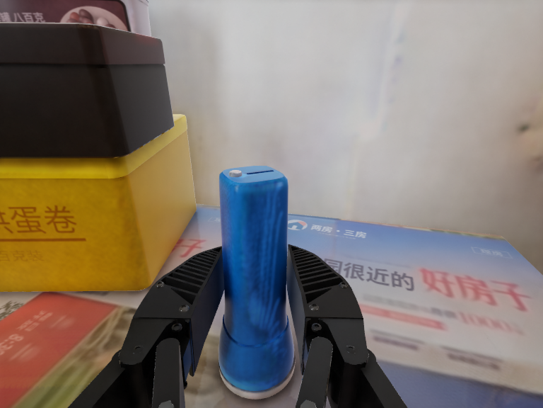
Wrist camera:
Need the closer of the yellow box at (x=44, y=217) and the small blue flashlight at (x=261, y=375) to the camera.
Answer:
The small blue flashlight
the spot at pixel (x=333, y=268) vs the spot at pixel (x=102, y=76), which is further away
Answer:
The spot at pixel (x=333, y=268)
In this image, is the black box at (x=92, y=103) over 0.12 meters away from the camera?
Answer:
Yep
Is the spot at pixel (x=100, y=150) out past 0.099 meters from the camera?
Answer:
Yep
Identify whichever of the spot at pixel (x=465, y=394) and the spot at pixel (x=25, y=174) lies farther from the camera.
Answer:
The spot at pixel (x=25, y=174)
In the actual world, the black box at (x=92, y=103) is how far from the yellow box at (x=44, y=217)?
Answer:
0.105 meters
